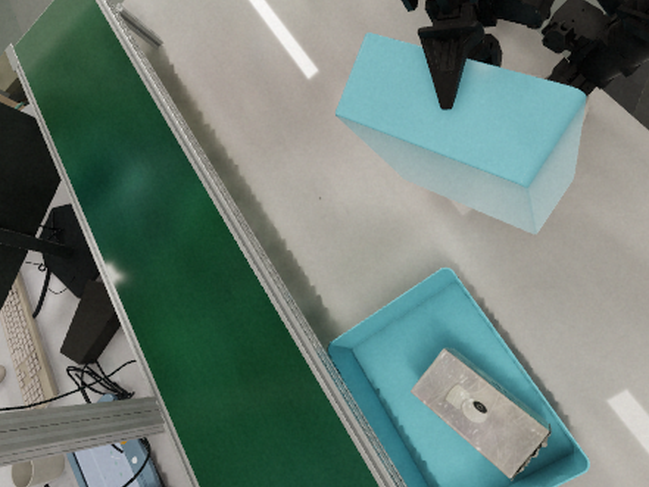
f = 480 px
**Estimate how far from the lens the grey box located at 468,390 is.**
684 mm

**How far away from the viewer does the empty blue tray located at 520,146 sit?**
452 mm

**camera to the point at 184,77 distance pls**
1158 mm

